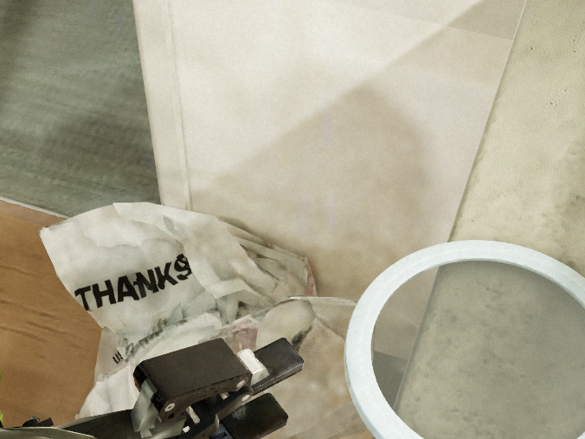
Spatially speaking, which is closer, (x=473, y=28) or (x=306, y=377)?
(x=473, y=28)

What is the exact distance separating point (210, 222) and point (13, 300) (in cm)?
58.3

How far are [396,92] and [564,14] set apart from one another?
0.258 meters

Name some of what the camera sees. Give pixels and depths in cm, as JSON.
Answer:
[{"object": "light blue round kitchenware", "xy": [455, 333], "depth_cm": 76.9}]

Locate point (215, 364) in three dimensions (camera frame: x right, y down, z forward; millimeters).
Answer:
(-41, 76, 611)

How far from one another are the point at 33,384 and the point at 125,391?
0.475 metres

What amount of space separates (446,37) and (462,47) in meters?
0.018

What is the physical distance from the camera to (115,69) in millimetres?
2156

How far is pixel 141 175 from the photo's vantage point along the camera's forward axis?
1.998 meters

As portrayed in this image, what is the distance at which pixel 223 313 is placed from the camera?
1.421m

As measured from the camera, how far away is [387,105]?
1.217 meters

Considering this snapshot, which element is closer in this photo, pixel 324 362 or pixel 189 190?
pixel 324 362

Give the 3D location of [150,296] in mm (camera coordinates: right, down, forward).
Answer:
(-179, 97, 1464)

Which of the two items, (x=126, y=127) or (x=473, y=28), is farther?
(x=126, y=127)

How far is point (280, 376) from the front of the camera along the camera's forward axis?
0.650 meters

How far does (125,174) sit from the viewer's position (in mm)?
1999

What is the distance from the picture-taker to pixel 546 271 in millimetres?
797

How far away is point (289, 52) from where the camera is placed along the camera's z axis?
120.4 centimetres
